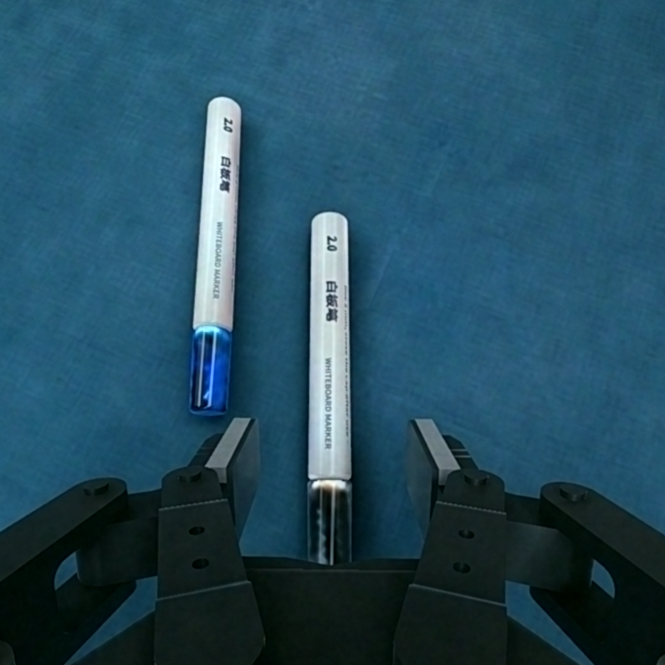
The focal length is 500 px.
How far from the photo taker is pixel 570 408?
199 mm

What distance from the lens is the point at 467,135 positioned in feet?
0.79

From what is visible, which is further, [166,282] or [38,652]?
[166,282]

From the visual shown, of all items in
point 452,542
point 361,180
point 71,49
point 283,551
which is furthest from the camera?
point 71,49

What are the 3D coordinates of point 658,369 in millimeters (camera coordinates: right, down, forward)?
(131, 15, 204)

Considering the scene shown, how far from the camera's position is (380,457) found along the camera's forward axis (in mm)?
192

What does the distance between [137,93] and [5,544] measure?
22.8 cm

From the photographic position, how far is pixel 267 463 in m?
0.19

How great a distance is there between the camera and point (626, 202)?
0.23 m

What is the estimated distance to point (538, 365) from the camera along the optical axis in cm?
20.5

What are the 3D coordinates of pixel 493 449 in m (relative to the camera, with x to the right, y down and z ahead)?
(0.062, 0.045, 0.193)

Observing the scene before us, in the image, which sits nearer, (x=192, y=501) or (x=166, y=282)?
(x=192, y=501)

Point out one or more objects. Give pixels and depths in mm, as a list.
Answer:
- white marker [325, 316]: 195 mm

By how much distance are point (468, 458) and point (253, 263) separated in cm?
12.9

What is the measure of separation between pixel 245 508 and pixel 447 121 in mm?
199

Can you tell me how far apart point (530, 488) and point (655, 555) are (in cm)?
11.0

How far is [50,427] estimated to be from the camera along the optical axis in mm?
196

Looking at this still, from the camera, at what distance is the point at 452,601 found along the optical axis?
0.199 ft
